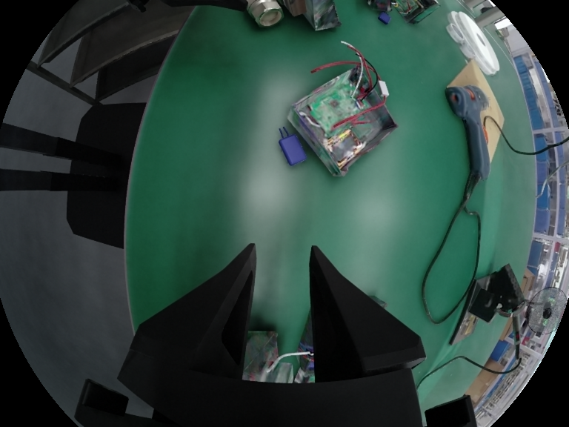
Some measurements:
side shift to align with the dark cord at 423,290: 19.6 centimetres to the right
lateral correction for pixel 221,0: left
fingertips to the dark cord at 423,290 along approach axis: 5.6 centimetres
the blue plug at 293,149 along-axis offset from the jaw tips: 10.1 centimetres
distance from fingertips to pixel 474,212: 34.4 centimetres
